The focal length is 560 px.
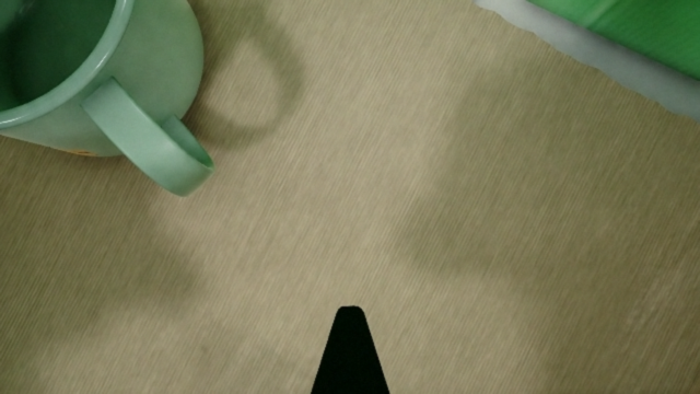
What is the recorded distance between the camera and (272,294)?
22.7 cm

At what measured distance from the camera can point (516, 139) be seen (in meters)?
0.229

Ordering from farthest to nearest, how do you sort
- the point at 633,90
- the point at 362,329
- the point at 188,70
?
the point at 633,90, the point at 188,70, the point at 362,329

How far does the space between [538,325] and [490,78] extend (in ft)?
0.337

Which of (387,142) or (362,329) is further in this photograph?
(387,142)

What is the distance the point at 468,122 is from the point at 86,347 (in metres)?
0.181

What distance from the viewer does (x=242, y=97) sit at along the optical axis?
23.1 cm

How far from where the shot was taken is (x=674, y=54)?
21.9 centimetres

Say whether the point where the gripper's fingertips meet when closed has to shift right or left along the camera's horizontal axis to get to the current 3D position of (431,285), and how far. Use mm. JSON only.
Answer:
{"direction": "right", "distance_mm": 33}

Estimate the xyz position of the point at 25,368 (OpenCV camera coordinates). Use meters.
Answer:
(-0.132, 0.070, 0.227)

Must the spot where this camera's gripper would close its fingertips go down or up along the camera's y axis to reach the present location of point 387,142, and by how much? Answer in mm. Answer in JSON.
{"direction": "up", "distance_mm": 49}

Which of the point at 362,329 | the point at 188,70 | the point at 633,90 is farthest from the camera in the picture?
the point at 633,90

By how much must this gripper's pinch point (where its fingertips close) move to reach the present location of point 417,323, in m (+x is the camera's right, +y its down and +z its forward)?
(0.027, 0.025, 0.107)

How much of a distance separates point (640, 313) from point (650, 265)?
20 millimetres

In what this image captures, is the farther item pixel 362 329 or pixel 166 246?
pixel 166 246

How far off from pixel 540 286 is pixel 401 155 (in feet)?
0.253

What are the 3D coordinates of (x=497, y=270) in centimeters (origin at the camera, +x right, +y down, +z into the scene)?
(6.0, 3.0, 22.6)

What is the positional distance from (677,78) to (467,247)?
0.370 feet

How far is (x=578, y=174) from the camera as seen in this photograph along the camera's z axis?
228 millimetres

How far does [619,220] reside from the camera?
0.744 feet

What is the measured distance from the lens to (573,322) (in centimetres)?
22.5

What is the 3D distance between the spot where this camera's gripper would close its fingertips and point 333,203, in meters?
0.112

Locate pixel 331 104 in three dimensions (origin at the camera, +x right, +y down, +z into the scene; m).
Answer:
(-0.007, -0.038, 0.231)

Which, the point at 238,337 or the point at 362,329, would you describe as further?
the point at 238,337

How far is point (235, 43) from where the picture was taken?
232 mm

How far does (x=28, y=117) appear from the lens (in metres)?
0.147
